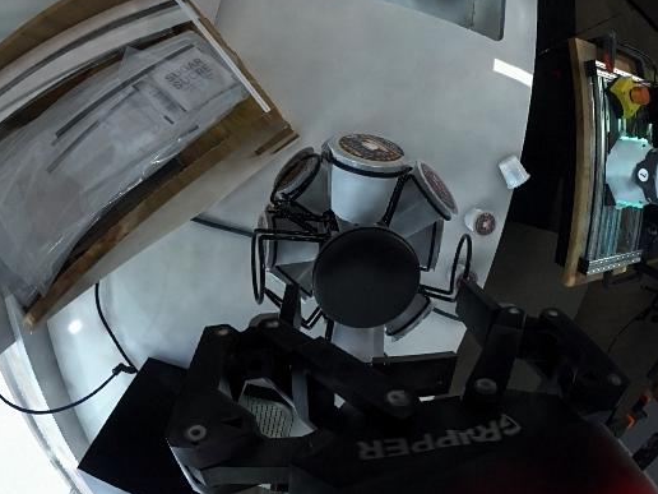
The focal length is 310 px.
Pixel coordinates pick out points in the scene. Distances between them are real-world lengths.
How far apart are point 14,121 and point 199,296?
1.478ft

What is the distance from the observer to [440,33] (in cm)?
42.1

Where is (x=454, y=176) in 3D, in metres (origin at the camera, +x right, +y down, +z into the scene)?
(0.220, -0.120, 0.501)

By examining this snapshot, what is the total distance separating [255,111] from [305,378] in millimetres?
185

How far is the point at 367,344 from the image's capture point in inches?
8.16

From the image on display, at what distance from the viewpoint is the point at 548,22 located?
1.092 meters

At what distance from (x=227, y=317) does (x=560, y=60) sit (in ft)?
3.291

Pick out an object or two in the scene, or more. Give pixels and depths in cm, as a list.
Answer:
- brown organizer (240,134): 15.8 cm
- white coffee pod (511,165): 46.0 cm
- clear plastic pack (69,138): 11.9 cm
- long flat white packet (37,86): 11.1 cm
- long white strips (45,61): 11.6 cm

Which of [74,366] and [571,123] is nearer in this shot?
[571,123]

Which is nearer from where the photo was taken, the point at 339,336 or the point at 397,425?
the point at 397,425

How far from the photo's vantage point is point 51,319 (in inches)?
22.12

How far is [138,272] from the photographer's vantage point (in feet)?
1.739

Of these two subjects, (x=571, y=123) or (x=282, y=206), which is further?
(x=571, y=123)

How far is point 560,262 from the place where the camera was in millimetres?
693

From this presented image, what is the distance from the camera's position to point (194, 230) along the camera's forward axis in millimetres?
510

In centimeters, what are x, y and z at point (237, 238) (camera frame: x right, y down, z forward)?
(-15.7, -1.5, 51.8)

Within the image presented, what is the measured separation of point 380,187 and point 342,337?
0.350 feet

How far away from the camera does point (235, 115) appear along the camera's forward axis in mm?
204
